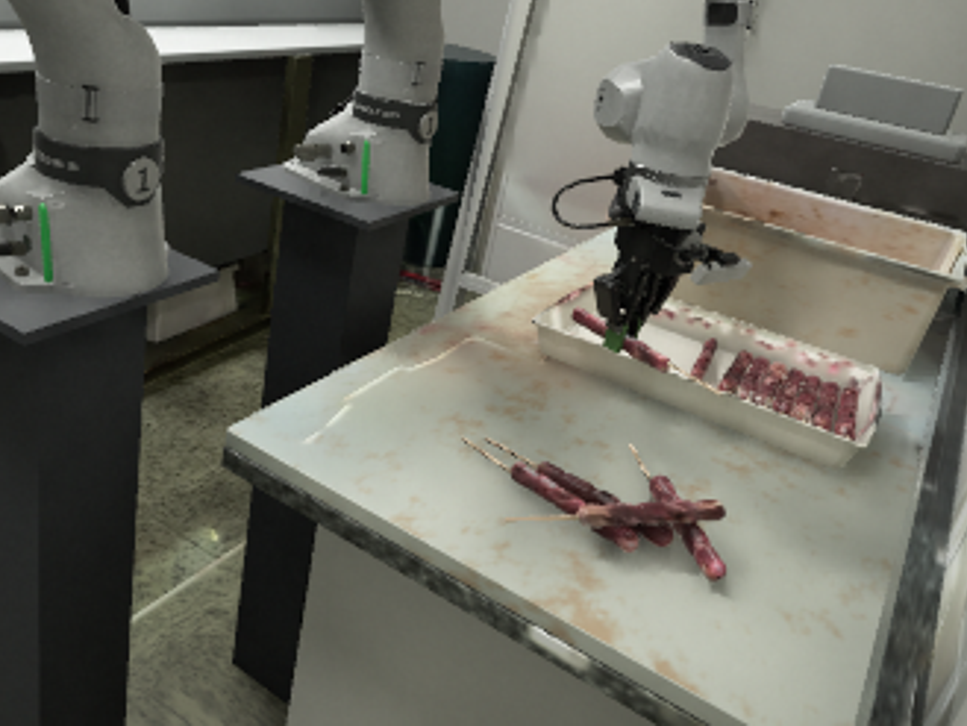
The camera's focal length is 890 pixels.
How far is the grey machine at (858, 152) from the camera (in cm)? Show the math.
Physical span ≈ 24.0 cm
Opposite edges: (844, 199), (883, 73)
Apparent span = √((883 - 844)² + (199 - 73)²) = 132 px
Depth = focal length · physical span / apparent span = 890 · 24.0 / 132 = 161.8 cm
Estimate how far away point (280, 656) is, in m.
1.586
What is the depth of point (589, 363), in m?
1.184
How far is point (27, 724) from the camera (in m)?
1.063
